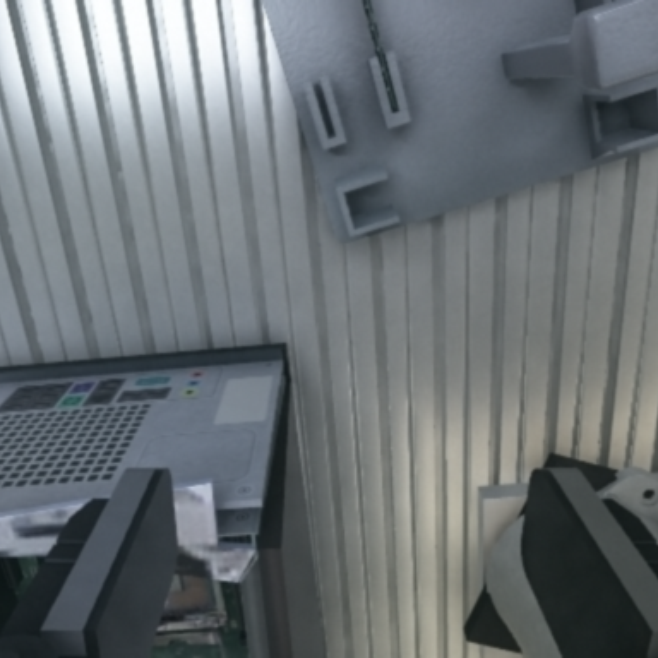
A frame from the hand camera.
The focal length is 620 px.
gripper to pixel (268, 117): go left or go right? With the gripper as reference, pixel (268, 117) sits to the left.
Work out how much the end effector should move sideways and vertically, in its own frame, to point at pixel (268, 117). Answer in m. Aligning the claw with pixel (268, 117) in the end effector's frame takes 0.036m left and 0.057m up.
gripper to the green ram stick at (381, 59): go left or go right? With the gripper as reference, the green ram stick at (381, 59) sits to the right.
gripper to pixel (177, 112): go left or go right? With the gripper as reference, pixel (177, 112) sits to the left.
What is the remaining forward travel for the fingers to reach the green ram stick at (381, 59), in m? In the gripper's forward direction, the gap from the tips to the green ram stick at (381, 59) measures 0.272m.
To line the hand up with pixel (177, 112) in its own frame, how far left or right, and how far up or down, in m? The alignment correction needed for pixel (177, 112) in the gripper frame is 0.093m left and 0.059m up.
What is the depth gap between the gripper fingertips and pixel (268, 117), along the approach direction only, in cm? In the pointing direction, the distance still to close between the jaws and pixel (268, 117) is 30.7cm.
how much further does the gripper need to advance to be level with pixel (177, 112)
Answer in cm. The gripper's remaining advance to be level with pixel (177, 112) is 31.8cm.
